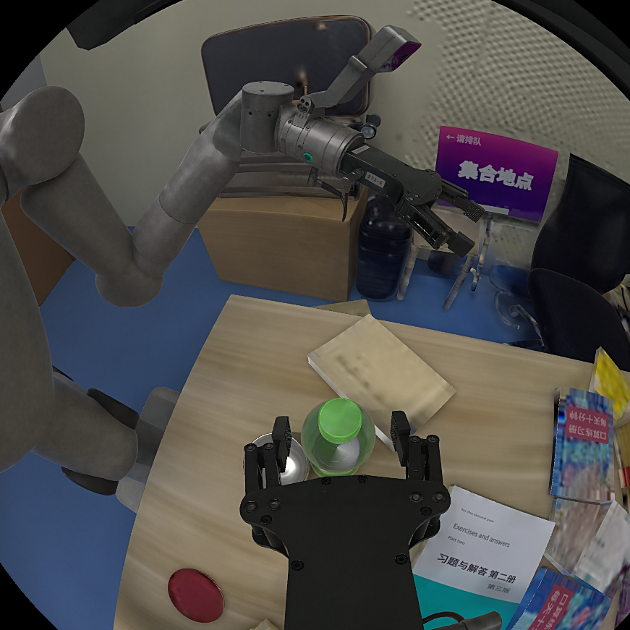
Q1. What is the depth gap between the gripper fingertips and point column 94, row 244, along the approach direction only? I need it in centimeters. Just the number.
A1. 15.6

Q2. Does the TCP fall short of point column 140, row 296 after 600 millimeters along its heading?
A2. No.

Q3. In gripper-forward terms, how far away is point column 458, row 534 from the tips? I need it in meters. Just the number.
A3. 0.024

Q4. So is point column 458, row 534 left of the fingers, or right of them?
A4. right

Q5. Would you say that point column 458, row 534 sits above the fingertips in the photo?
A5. No.

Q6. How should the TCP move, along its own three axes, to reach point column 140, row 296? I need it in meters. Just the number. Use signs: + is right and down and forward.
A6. [-0.323, -0.031, 0.259]

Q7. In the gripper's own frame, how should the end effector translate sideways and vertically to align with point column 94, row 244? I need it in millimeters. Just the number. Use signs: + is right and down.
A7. [-313, -130]

